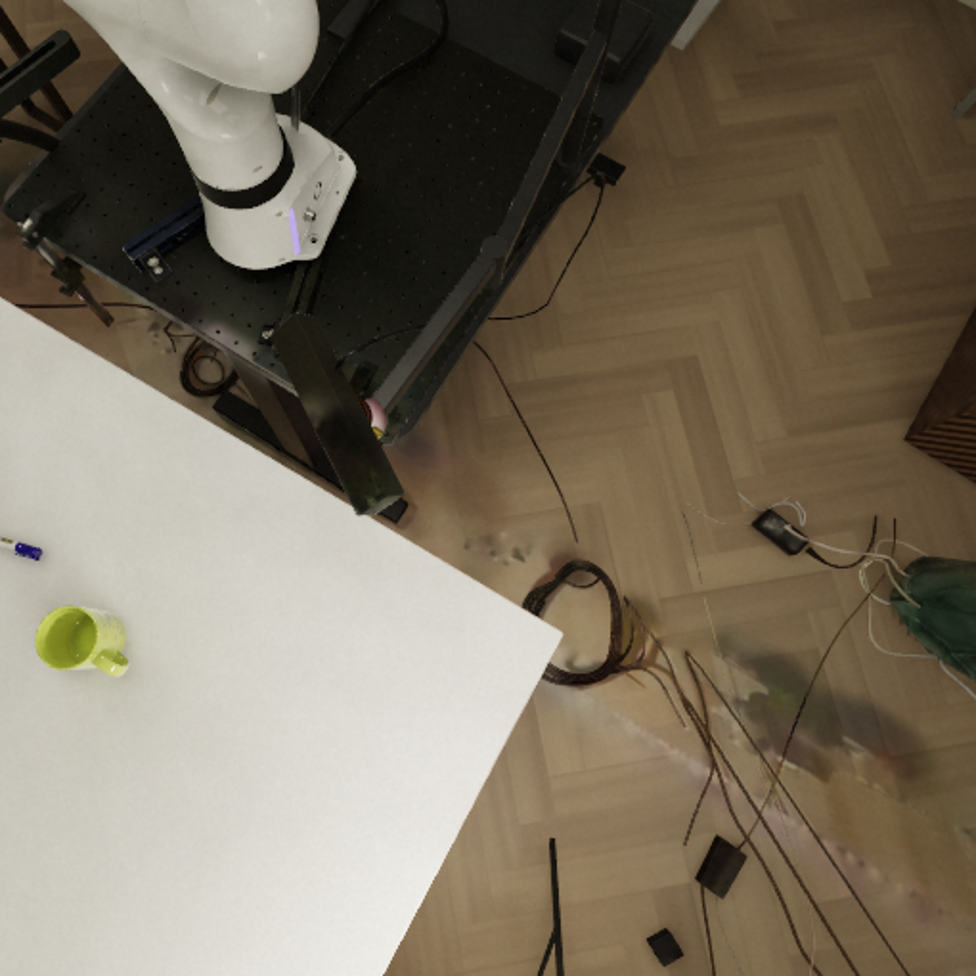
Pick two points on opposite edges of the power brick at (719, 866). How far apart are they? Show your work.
Actual span ~ 11.1 cm
Endpoints: (708, 887), (732, 844)
Span in the image = sqrt((732 - 708)**2 + (887 - 844)**2) = 49 px
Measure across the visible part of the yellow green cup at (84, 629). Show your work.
Actual span ~ 8.0 cm
Endpoints: (80, 669), (87, 608)
Span in the image = sqrt((87 - 80)**2 + (669 - 608)**2) = 61 px
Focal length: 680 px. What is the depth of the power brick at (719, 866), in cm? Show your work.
Depth = focal length * actual span / span in the image = 680 * 11.1 / 49 = 154.0 cm
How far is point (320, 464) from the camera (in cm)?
174.4
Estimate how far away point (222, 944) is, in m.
0.918
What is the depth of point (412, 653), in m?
1.018
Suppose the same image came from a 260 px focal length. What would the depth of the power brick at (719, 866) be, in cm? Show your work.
Depth = focal length * actual span / span in the image = 260 * 11.1 / 49 = 58.9 cm
